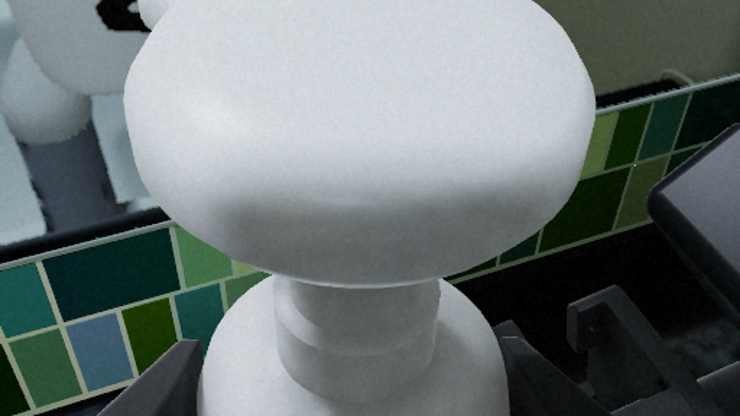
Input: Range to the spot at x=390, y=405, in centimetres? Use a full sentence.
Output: Measured from the camera, the spot at x=390, y=405 is 9.7 centimetres away.
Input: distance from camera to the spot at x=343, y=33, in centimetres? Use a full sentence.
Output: The z-distance from the camera to the spot at x=343, y=33 is 7.5 centimetres.
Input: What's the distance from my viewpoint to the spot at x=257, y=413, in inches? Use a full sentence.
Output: The spot at x=257, y=413 sits 3.9 inches from the camera.
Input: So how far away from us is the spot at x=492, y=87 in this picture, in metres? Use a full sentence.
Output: The spot at x=492, y=87 is at a depth of 0.070 metres.
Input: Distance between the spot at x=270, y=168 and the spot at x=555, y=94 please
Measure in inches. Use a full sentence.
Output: The distance of the spot at x=270, y=168 from the spot at x=555, y=94 is about 1.0 inches.
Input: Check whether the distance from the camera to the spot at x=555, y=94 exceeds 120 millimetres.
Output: No.
